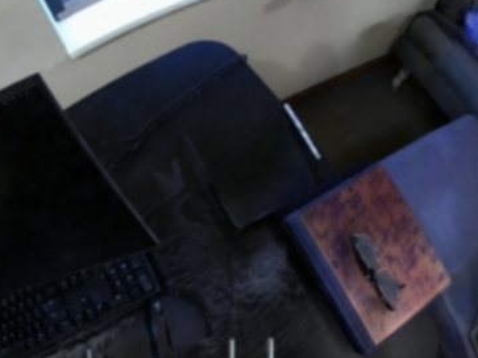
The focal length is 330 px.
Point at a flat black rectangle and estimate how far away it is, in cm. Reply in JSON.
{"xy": [264, 174], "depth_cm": 52.6}
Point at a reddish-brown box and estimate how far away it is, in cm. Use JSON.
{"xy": [368, 319], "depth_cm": 42.2}
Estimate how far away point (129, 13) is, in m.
0.577
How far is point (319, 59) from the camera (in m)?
1.136
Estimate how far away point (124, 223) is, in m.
0.310
